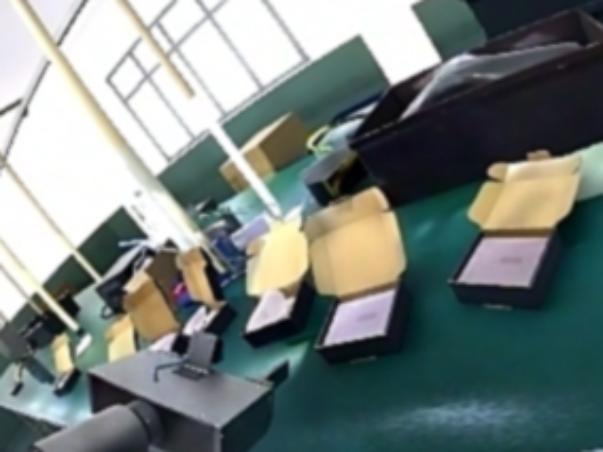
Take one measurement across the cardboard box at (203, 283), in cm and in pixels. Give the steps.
Real size ≈ 17.7 cm
Opposite edges: (189, 248), (224, 332)
Size in the image = √((224 - 189)² + (332 - 248)²) = 91 px
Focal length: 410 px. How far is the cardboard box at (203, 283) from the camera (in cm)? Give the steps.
Distance = focal length × real size / size in the image = 410 × 17.7 / 91 = 79.7 cm
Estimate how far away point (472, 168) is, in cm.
63.8
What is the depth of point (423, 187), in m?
0.69
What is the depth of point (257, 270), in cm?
72.0
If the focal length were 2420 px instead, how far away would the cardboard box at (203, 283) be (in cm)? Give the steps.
Distance = focal length × real size / size in the image = 2420 × 17.7 / 91 = 470.7 cm
